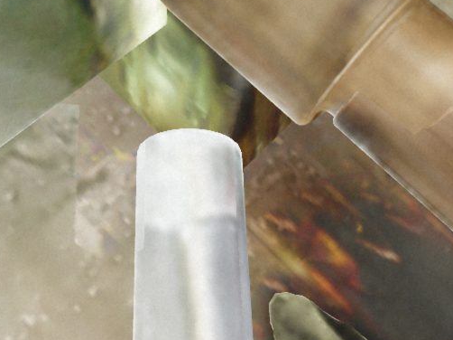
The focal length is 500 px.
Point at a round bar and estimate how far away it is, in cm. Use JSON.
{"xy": [181, 275], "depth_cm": 8.8}
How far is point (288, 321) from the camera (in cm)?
19.4
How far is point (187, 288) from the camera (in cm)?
8.7
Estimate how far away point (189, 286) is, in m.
0.09
